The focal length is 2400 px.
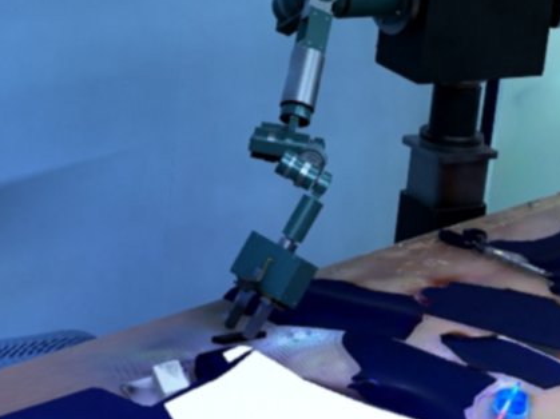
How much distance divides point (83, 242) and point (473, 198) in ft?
3.604

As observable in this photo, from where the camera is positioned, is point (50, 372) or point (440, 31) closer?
point (50, 372)

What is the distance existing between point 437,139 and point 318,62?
0.474m

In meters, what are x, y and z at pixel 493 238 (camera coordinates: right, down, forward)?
(0.429, 0.058, 4.798)

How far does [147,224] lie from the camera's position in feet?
19.029

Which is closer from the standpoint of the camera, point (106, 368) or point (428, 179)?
point (106, 368)

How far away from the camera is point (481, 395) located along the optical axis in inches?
158.33

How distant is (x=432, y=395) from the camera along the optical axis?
398.4 centimetres

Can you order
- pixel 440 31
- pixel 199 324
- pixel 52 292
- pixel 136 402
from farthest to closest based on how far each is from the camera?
1. pixel 52 292
2. pixel 440 31
3. pixel 199 324
4. pixel 136 402

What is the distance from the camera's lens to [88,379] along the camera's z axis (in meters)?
3.926

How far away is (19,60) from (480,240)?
1.192 meters

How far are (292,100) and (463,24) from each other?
48.1 centimetres

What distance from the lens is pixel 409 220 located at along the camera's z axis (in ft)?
16.390

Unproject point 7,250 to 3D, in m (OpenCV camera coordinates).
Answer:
(-0.618, 0.092, 5.449)

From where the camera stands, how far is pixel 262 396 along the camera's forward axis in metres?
3.848

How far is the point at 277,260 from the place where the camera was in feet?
13.489

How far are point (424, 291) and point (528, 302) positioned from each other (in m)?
0.196

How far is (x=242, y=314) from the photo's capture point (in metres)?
4.168

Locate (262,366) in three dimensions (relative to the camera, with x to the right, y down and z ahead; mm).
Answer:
(-29, 260, 3969)

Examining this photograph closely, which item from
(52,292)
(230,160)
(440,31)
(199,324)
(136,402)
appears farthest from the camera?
(230,160)

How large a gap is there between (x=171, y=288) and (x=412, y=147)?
3.838 feet

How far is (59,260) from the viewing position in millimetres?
5594

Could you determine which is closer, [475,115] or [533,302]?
[533,302]
